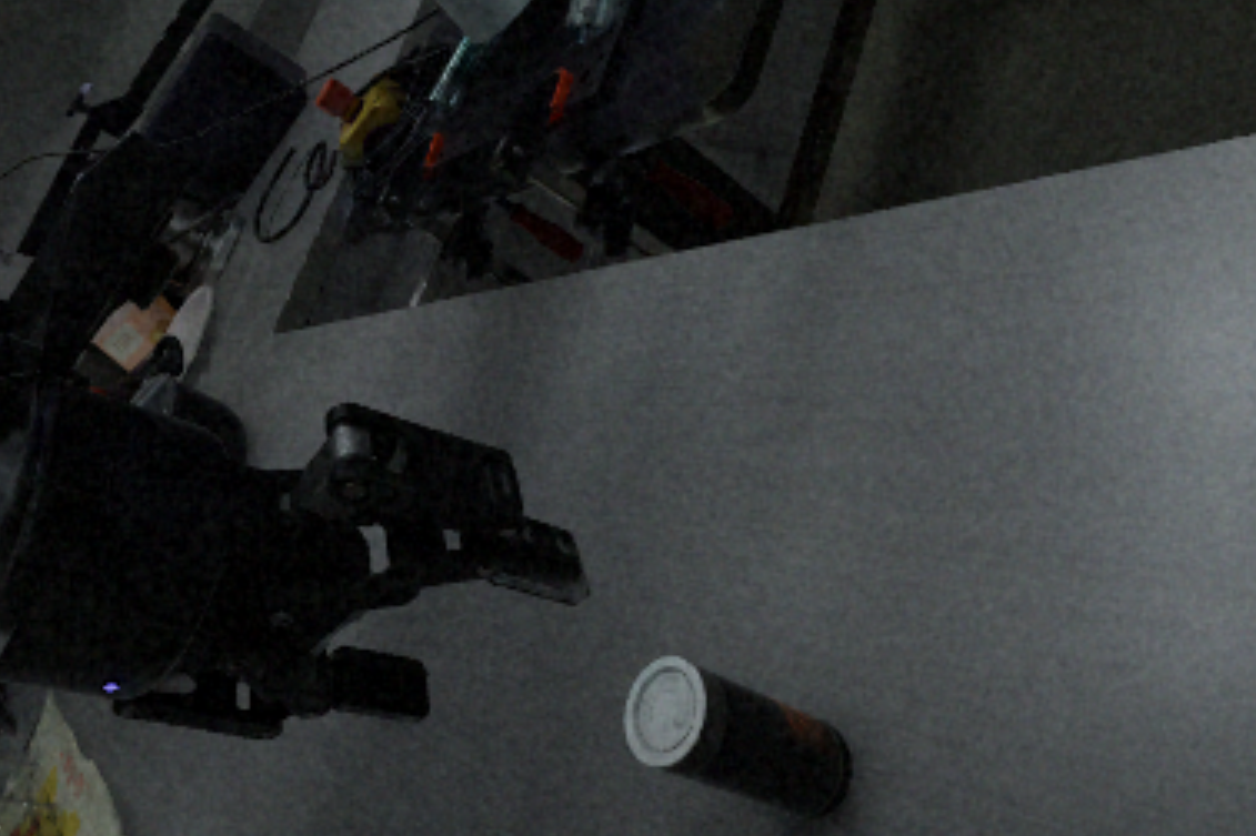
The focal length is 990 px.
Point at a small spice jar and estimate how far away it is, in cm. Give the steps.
Location: (751, 767)
Endpoints: (756, 802), (790, 706)
Size in pixels = sqrt((790 - 756)^2 + (802 - 706)^2) = 102 px
Physical size ≈ 3.8 cm
Depth = focal length * physical size / size in pixels = 990 * 3.8 / 102 = 36.9 cm
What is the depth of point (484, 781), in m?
0.569
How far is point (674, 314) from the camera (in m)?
0.625
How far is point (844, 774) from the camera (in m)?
0.393
